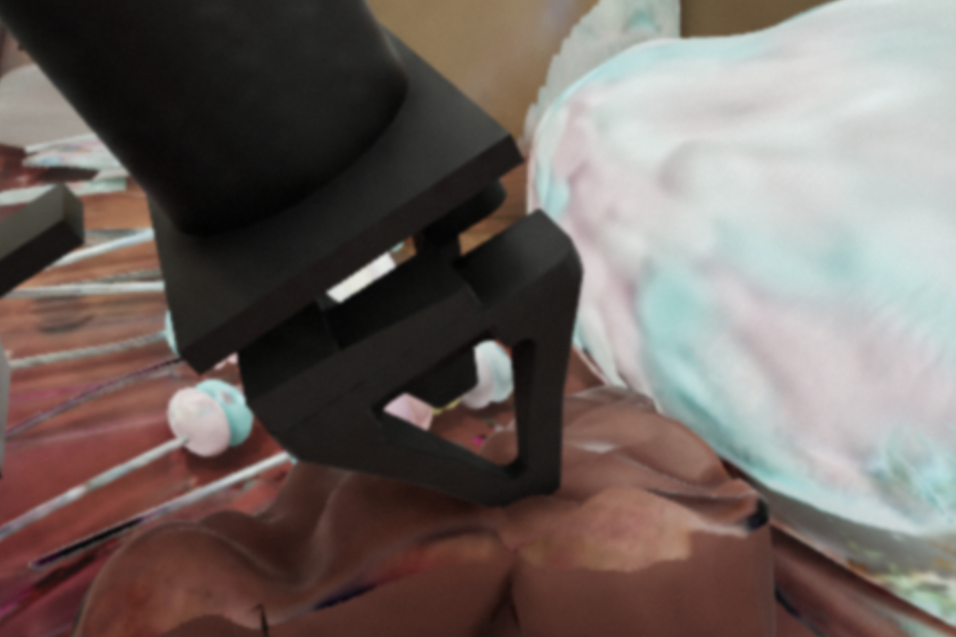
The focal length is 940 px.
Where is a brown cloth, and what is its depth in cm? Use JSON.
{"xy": [331, 623], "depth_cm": 22.7}
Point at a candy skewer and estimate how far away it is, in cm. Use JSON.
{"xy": [195, 420], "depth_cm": 33.3}
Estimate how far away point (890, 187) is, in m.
0.292
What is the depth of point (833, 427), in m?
0.281
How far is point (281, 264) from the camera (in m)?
0.158
